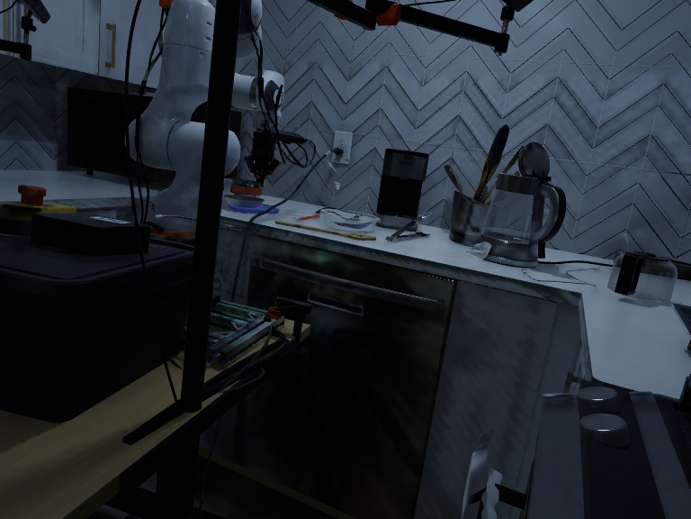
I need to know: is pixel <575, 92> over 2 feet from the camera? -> Yes.
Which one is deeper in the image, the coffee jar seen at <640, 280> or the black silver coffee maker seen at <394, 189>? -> That's the black silver coffee maker.
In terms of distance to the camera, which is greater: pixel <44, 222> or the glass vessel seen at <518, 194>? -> The glass vessel seen at <518, 194> is the farther one.
